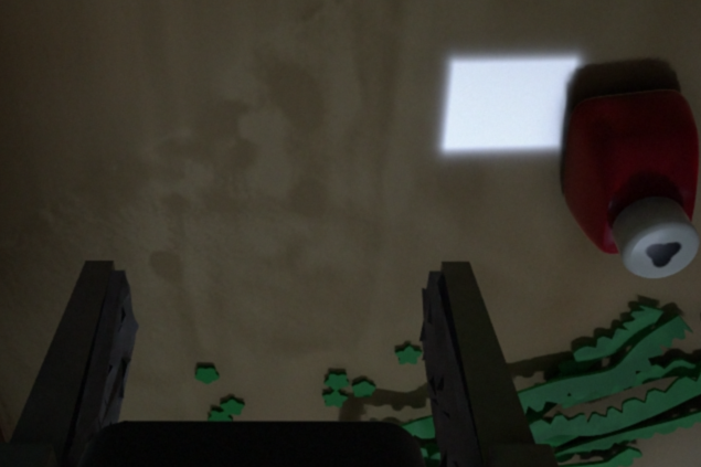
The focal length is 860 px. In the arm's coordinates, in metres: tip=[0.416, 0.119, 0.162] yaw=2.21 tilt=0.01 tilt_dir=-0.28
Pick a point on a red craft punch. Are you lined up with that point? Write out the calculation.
Red craft punch: at (644, 189)
Where the gripper would land: (284, 103)
Offset right in the image ≈ 0.075 m
Offset up in the image ≈ -0.007 m
Image right, in the arm's axes = (cos(yaw), sin(yaw)) = (cos(2.21), sin(2.21)) = (-0.597, 0.803)
Image up, in the arm's axes = (-sin(yaw), cos(yaw)) = (-0.803, -0.597)
Move = offset right × image right + offset up × image up = 0.075 × (-0.597, 0.803) + (-0.007) × (-0.803, -0.597) = (-0.039, 0.064) m
Target = tip + move = (0.416, 0.119) + (-0.039, 0.064) = (0.377, 0.183) m
Distance to move = √((-0.039)² + 0.064²) = 0.075 m
Lined up (within 0.02 m)? 0.075 ≥ 0.02, so no
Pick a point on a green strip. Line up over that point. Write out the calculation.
Green strip: at (543, 394)
Where the gripper would land: (284, 103)
Offset right in the image ≈ 0.072 m
Offset up in the image ≈ -0.086 m
Image right, in the arm's axes = (cos(yaw), sin(yaw)) = (cos(2.21), sin(2.21)) = (-0.597, 0.803)
Image up, in the arm's axes = (-sin(yaw), cos(yaw)) = (-0.803, -0.597)
Move = offset right × image right + offset up × image up = 0.072 × (-0.597, 0.803) + (-0.086) × (-0.803, -0.597) = (0.026, 0.109) m
Target = tip + move = (0.416, 0.119) + (0.026, 0.109) = (0.442, 0.228) m
Distance to move = √(0.026² + 0.109²) = 0.112 m
Lined up to begin with (within 0.02 m)? 0.112 ≥ 0.02, so no
